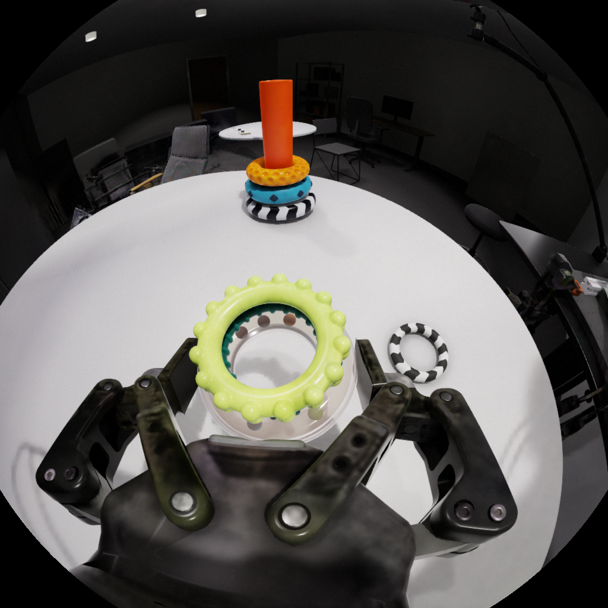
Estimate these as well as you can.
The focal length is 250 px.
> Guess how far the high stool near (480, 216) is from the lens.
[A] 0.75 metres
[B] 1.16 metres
[B]
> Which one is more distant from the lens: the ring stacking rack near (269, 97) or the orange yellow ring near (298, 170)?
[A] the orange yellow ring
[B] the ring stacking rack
[A]
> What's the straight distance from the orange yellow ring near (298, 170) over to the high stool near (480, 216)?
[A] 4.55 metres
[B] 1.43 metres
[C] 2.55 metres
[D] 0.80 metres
[B]
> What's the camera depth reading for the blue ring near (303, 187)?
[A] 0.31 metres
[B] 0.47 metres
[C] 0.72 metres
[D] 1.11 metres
[A]
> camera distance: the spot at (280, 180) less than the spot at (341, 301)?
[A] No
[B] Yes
[A]
